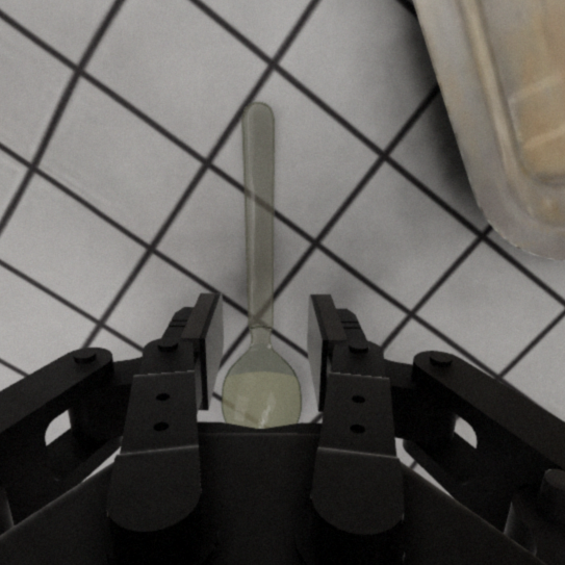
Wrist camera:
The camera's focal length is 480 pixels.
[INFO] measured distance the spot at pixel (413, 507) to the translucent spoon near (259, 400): 0.13 meters
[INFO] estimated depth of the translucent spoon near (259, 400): 0.20 meters
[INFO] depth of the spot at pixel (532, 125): 0.16 meters
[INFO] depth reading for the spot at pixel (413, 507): 0.07 meters
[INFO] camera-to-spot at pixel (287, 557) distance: 0.06 meters
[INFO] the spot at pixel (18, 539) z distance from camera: 0.06 meters
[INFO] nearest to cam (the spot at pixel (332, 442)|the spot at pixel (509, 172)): the spot at pixel (332, 442)
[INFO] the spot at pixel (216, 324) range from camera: 0.15 meters
